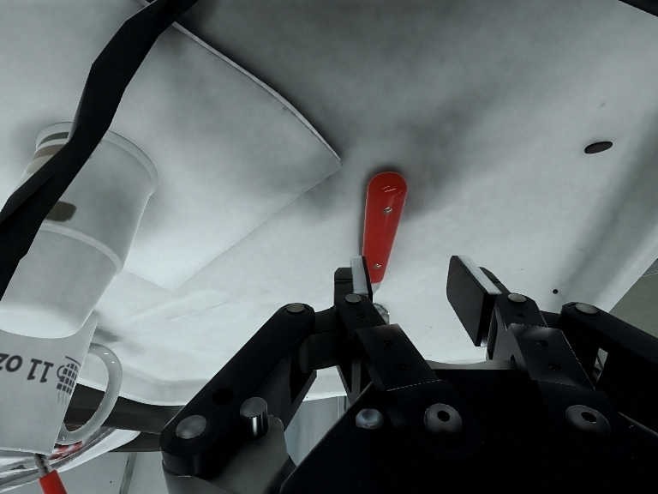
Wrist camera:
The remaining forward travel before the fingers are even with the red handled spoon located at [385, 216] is 0.015m.
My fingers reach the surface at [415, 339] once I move 0.042m right, 0.128m down and 0.138m forward.
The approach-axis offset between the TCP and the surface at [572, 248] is 0.051m.
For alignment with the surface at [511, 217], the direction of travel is right.
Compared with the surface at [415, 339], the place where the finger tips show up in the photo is higher.
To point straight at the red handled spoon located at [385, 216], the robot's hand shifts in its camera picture up.
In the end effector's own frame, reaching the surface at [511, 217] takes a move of 0.059m right, 0.018m up and 0.034m forward.
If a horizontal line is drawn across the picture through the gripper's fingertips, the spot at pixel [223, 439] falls below it.
